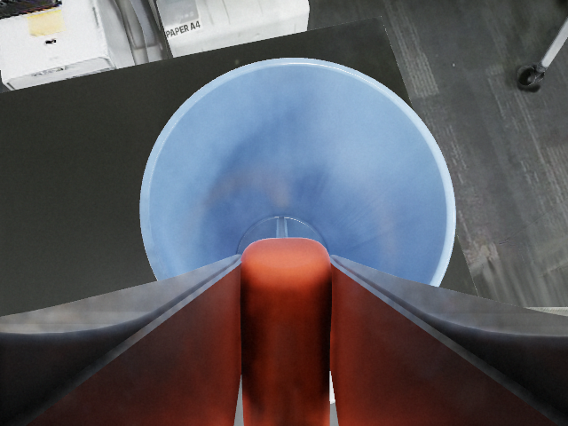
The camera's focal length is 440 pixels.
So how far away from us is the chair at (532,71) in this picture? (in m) 1.33
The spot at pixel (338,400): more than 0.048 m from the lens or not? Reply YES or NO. YES
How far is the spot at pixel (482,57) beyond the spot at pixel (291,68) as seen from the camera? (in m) 1.26
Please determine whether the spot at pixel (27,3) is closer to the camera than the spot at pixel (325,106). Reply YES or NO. NO
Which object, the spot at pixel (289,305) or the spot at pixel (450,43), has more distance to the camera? spot at pixel (450,43)
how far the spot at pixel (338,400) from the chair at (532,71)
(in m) 1.52
